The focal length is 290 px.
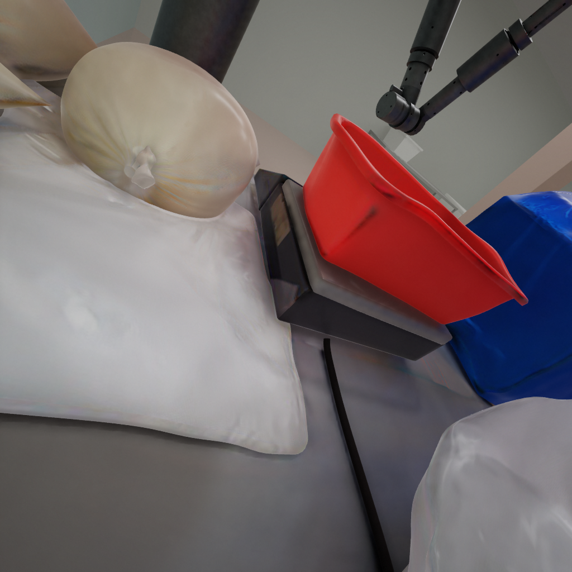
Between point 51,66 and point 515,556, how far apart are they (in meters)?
0.554

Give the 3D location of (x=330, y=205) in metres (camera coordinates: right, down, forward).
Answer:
(0.046, -0.083, 0.301)

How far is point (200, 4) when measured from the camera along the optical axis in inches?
18.28

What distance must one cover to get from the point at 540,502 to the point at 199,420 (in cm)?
20.5

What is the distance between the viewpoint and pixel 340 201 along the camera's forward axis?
28.5 centimetres

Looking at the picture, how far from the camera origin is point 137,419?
17.6 cm

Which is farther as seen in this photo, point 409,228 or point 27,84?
point 27,84

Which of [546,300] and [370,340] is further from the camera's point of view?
[546,300]

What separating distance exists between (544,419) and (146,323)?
27.6 cm

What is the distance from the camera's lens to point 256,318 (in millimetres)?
293

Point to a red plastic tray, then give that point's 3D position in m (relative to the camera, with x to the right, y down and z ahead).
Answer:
(395, 251), at (0.108, -0.034, 0.290)

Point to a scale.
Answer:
(351, 314)

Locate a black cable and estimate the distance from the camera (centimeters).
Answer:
(370, 502), 23.8 centimeters

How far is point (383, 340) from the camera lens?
37.2 centimetres

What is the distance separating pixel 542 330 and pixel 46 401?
62.4cm

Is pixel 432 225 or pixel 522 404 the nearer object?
pixel 522 404

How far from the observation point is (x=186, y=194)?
318mm

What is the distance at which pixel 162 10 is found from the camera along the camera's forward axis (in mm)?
490

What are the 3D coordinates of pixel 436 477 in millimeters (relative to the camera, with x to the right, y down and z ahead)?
(78, 100, 152)

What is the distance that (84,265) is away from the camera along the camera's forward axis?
22.0 centimetres
